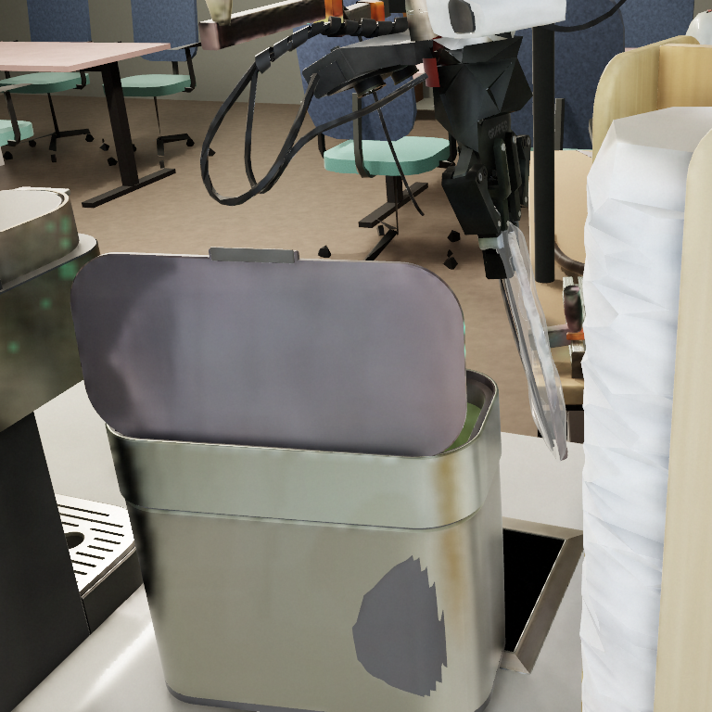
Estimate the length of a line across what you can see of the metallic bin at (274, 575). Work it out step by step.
Real size: about 24.5 cm
Opposite edges: (118, 484), (500, 475)
Size in the image = sqrt((500 - 118)^2 + (484 - 475)^2) = 382 px
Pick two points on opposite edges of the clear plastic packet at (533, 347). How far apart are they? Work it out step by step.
Real size: about 19.4 cm
Opposite edges: (504, 230), (562, 460)
Size in the image = sqrt((562 - 504)^2 + (460 - 230)^2) = 237 px
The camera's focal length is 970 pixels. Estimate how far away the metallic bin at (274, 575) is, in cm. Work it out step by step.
Depth = focal length * real size / size in the image = 970 * 24.5 / 382 = 62.2 cm
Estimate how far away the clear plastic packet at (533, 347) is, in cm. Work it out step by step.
Depth = focal length * real size / size in the image = 970 * 19.4 / 237 = 79.4 cm
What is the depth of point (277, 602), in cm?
64.3
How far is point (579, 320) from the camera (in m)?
1.242
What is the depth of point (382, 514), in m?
0.596
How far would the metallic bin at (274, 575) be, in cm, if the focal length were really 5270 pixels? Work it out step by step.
Depth = focal length * real size / size in the image = 5270 * 24.5 / 382 = 338.0 cm
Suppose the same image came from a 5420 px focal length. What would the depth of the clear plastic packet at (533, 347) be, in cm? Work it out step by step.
Depth = focal length * real size / size in the image = 5420 * 19.4 / 237 = 443.7 cm
